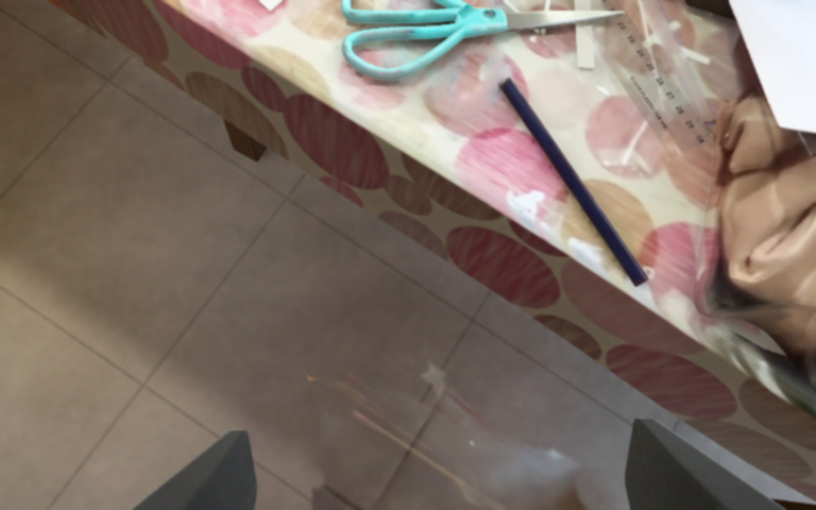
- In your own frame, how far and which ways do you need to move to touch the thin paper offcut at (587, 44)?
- right 9.4 centimeters, up 1.1 centimeters, forward 32.3 centimeters
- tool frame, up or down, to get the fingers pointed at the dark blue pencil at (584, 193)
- down
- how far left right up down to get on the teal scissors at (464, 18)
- right 2.1 centimeters, up 2.6 centimeters
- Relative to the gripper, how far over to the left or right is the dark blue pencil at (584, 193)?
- right 8.5 centimeters
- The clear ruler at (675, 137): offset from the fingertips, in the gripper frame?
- right 14.1 centimeters, down 3.4 centimeters, forward 28.7 centimeters
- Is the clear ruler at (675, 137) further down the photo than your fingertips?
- no
